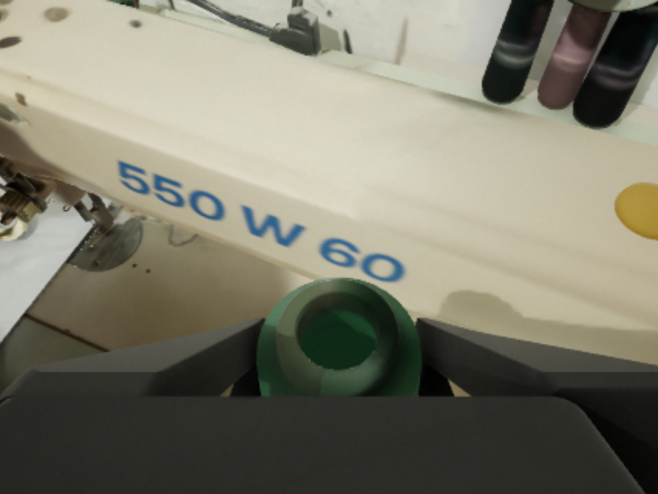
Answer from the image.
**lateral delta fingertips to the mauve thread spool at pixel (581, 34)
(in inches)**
8.5 in to the right

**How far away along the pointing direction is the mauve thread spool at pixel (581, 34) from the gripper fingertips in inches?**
14.0 in

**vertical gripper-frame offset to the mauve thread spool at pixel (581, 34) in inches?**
4.0 in up

